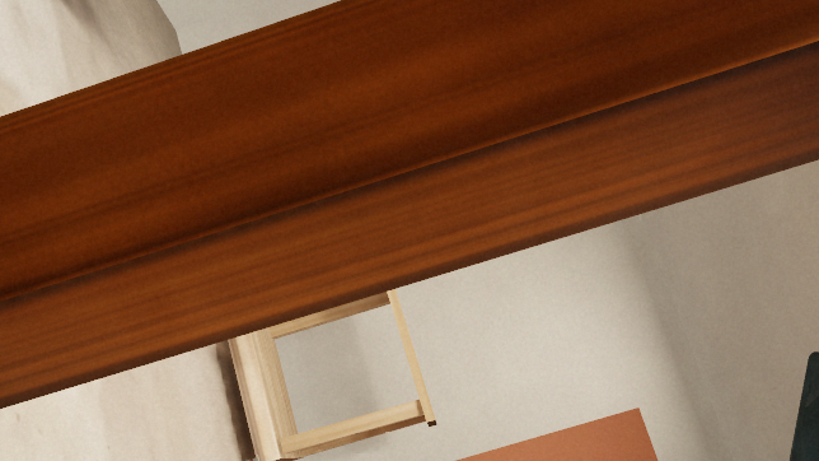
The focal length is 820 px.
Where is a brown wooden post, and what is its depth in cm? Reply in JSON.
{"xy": [445, 110], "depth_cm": 14.6}
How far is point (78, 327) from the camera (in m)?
0.16
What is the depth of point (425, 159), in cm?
14.2
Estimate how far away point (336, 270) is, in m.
0.17
